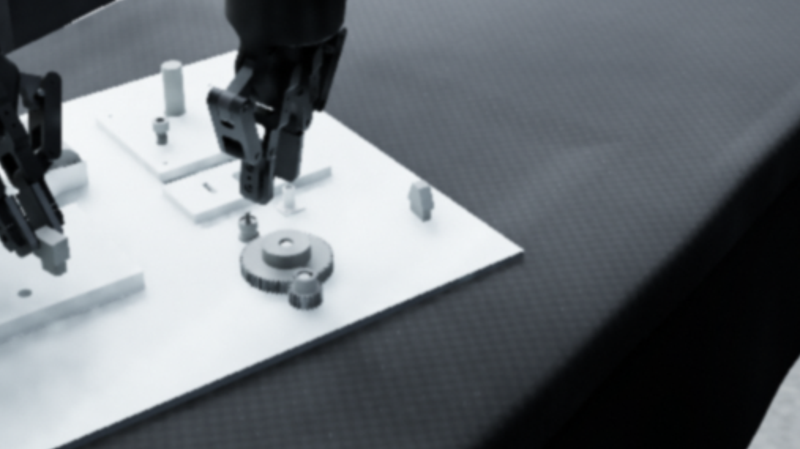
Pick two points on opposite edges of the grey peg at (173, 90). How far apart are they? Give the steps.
True size ≈ 4.4 cm
Edges: (171, 61), (175, 116)
Size in the image = √((175 - 171)² + (116 - 61)²) = 55 px
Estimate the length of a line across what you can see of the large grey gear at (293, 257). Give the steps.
True size ≈ 6.4 cm
Edges: (241, 273), (331, 247)
Size in the image = √((331 - 241)² + (273 - 247)²) = 94 px
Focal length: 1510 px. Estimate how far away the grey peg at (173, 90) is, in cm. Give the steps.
Depth = focal length × true size / size in the image = 1510 × 4.4 / 55 = 120.8 cm
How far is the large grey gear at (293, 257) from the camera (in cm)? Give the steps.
Depth = focal length × true size / size in the image = 1510 × 6.4 / 94 = 102.8 cm
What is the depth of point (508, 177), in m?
1.13
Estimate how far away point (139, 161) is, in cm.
113.9
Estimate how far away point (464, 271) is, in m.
1.01
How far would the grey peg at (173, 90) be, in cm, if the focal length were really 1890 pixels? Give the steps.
Depth = focal length × true size / size in the image = 1890 × 4.4 / 55 = 151.2 cm
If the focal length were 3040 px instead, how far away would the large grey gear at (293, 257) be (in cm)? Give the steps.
Depth = focal length × true size / size in the image = 3040 × 6.4 / 94 = 207.0 cm
